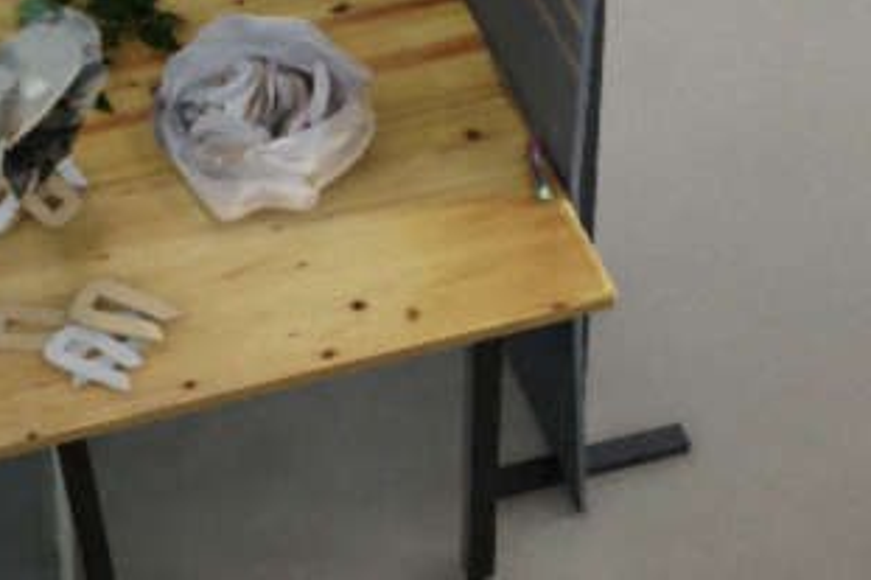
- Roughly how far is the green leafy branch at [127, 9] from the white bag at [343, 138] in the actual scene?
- About 1.4 ft, straight-line.
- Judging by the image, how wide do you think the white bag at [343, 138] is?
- Around 0.9 ft, I'd say.
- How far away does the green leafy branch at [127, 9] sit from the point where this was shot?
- The depth is 8.8 ft.
